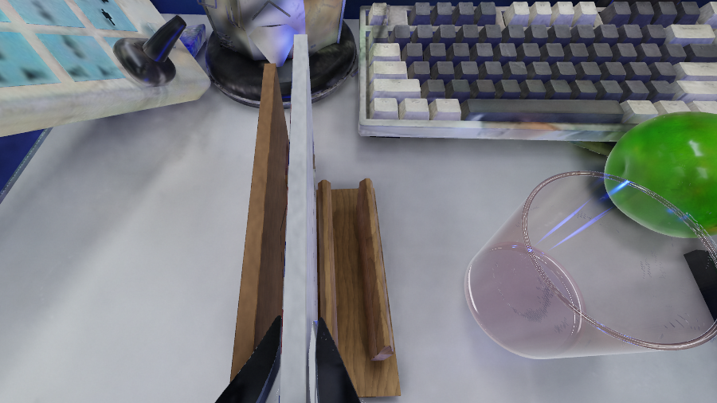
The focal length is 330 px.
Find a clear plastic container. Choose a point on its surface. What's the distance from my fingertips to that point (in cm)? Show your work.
Where the fingertips would meet: at (300, 329), depth ≈ 9.9 cm
Clear plastic container: at (601, 243), depth ≈ 18.6 cm
Forward = object depth − fingertip depth = 18.6 − 9.9 = 8.7 cm
Right of the fingertips ≈ 16.3 cm
Down from the fingertips ≈ -1.0 cm
Total distance = √(forward² + right² + down²) = √(8.7² + 16.3² + (-1.0)²) = 18.5 cm
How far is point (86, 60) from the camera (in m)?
0.202
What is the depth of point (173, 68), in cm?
24.2
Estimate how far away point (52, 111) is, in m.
0.178
